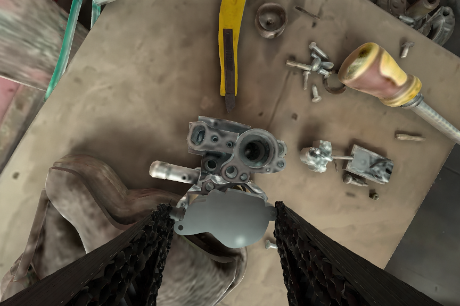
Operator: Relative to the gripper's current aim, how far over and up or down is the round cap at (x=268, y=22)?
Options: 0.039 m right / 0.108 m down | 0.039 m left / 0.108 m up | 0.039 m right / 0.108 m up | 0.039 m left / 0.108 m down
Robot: 0.039 m right / 0.108 m up
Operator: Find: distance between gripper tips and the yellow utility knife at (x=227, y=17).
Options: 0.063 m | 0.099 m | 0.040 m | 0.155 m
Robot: 0.155 m
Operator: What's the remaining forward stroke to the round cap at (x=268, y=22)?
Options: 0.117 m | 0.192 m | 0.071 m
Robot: 0.117 m
